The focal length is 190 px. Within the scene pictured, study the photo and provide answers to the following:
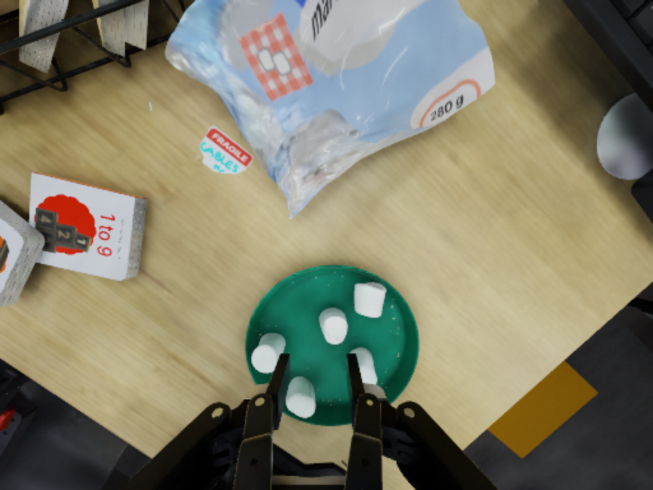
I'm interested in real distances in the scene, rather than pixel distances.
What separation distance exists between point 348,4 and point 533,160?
0.763 ft

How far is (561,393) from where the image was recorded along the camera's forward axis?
3.597ft

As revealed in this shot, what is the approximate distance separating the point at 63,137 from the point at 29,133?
32 millimetres

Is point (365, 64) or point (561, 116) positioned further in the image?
point (561, 116)

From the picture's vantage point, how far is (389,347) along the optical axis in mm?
220

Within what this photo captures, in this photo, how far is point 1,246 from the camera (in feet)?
0.58

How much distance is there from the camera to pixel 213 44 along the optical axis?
125mm

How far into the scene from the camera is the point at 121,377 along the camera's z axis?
0.738 feet

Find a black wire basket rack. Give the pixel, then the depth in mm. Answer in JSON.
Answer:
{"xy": [100, 10], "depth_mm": 133}

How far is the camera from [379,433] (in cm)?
8.1

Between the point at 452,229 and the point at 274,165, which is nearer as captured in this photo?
the point at 274,165

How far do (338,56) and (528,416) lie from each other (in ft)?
6.27

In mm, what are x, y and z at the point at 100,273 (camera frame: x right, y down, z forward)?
(-233, 30, 195)

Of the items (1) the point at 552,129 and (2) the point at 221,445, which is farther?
(1) the point at 552,129

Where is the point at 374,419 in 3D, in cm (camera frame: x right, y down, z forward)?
(2.2, 8.0, 8.7)

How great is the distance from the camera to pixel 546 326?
224 millimetres

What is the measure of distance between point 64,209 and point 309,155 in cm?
25.3

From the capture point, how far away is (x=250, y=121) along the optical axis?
155mm
